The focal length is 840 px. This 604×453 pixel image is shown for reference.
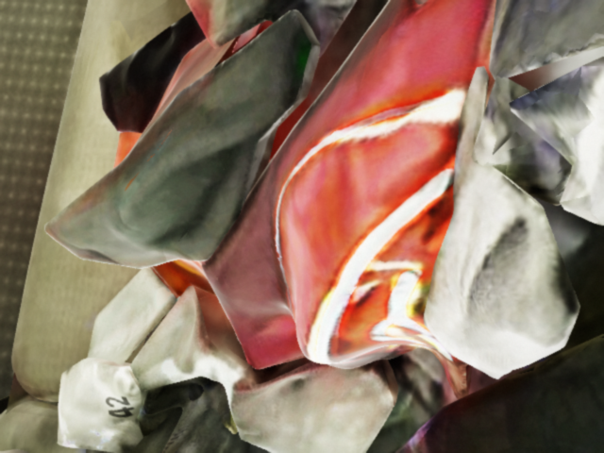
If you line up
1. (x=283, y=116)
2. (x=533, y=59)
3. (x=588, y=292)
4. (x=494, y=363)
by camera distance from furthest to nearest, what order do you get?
(x=283, y=116), (x=588, y=292), (x=494, y=363), (x=533, y=59)

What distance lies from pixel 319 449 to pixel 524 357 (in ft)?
0.679

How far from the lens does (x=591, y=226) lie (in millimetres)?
441

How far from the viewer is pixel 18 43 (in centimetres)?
127.6

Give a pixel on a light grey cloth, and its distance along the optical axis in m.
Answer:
(489,265), 0.353 m

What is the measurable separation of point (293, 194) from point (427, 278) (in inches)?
3.20

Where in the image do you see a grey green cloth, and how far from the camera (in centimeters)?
[219,163], 48.3 centimeters

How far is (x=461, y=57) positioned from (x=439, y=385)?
21.9cm

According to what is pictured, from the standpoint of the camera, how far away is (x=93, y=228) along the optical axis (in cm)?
49.8

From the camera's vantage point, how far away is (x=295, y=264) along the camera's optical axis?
0.450m

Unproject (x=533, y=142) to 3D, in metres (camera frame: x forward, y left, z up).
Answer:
(0.356, -0.099, 0.036)

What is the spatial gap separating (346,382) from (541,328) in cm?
22.4

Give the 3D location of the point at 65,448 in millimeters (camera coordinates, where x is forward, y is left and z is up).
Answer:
(664, 188, -177)

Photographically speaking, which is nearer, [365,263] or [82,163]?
[365,263]

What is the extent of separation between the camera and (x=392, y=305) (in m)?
0.412

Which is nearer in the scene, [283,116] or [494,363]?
[494,363]

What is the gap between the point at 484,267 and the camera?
1.166ft

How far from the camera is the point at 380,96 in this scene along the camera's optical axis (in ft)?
1.315

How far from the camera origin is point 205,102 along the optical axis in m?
0.479

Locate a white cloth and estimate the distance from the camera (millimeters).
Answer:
[93, 391], 597 millimeters
